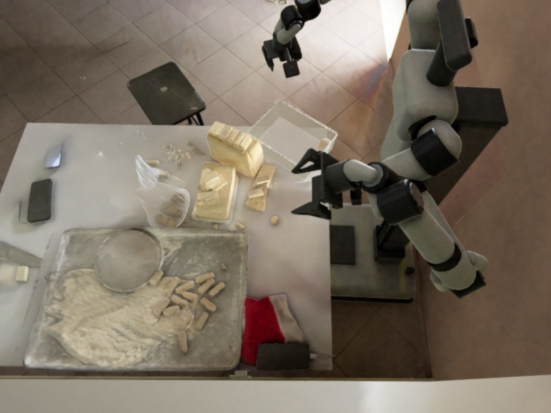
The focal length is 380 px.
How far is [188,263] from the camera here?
1.255 m

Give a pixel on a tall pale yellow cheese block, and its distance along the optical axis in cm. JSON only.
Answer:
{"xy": [250, 167], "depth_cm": 131.2}

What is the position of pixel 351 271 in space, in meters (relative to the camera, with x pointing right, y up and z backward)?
(0.359, -0.305, -1.782)

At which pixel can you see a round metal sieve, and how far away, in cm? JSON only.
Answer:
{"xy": [139, 263], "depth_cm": 125.2}

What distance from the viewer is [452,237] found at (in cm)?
80.4

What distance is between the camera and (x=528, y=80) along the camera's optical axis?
1.025m

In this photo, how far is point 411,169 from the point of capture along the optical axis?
0.826 m

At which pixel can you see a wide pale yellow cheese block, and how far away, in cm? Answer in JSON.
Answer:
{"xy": [208, 211], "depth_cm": 125.8}

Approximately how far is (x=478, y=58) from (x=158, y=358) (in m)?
1.440

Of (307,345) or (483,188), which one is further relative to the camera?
(483,188)

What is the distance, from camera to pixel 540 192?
3.190 feet

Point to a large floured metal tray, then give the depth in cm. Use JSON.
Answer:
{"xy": [77, 341], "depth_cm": 115.6}

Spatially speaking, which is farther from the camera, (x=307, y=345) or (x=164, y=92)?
(x=164, y=92)

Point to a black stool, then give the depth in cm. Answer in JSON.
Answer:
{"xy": [179, 97], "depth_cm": 194.9}

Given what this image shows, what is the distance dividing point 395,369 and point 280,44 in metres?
1.511

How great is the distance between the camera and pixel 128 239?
1260 mm

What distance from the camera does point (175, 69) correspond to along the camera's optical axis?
203.0 centimetres

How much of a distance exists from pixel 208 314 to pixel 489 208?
3.167 feet

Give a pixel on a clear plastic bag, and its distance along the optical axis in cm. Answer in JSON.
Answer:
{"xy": [164, 204], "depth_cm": 125.9}

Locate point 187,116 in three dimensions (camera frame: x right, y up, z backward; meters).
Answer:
(-0.426, 0.438, -1.903)

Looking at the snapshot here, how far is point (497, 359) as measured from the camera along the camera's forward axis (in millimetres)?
1175

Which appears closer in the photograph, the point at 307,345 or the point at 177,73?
the point at 307,345

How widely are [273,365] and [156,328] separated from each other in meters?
0.366
